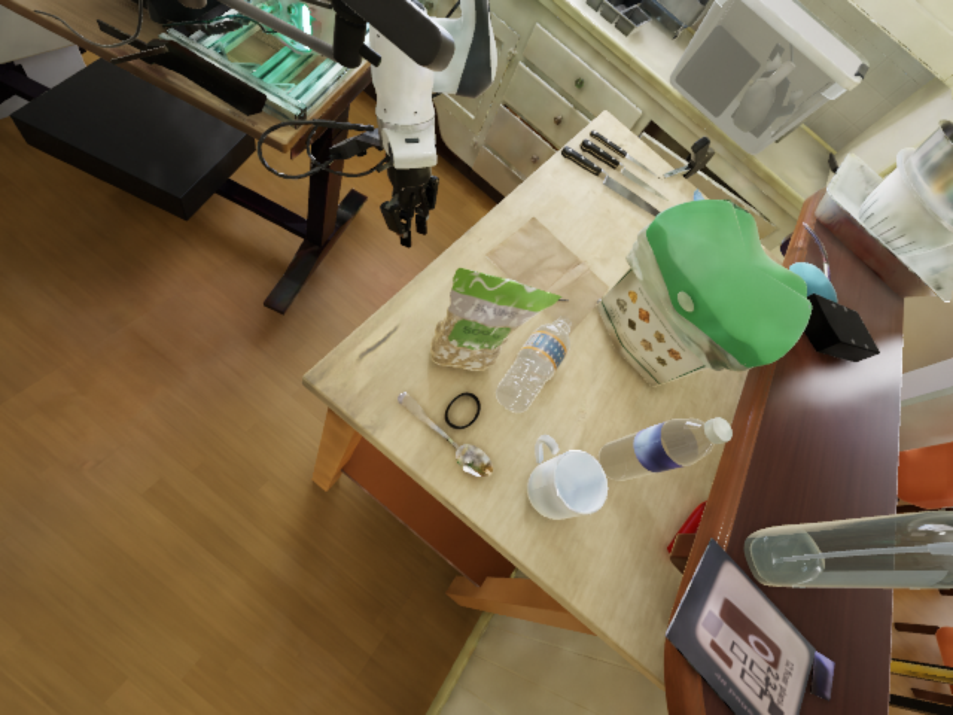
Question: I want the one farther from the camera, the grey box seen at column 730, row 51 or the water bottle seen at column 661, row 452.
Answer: The grey box.

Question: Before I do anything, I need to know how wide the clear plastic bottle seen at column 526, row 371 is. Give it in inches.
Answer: ~2.5 inches.

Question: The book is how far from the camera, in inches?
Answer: ~18.9 inches.

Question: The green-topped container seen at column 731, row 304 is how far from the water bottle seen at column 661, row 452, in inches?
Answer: ~9.2 inches.

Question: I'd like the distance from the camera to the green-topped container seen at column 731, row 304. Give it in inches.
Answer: ~24.3 inches.

